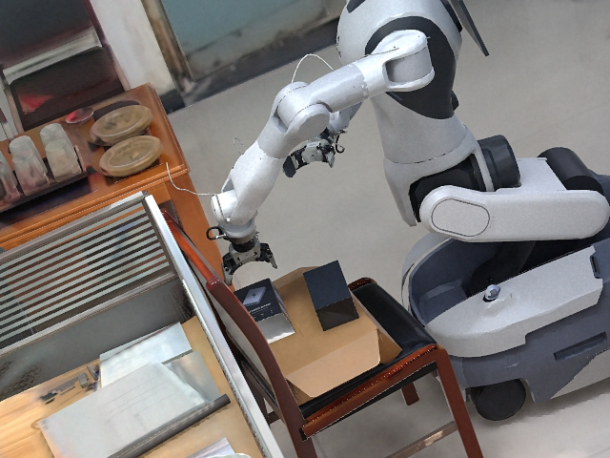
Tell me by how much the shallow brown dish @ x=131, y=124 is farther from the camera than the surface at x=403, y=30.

1.40 m

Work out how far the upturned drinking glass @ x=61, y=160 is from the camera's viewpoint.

5.27 m

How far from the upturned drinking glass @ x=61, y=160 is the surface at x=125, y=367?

1.48 m

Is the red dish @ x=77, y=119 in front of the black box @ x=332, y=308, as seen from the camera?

nope

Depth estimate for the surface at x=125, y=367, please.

3.94 m

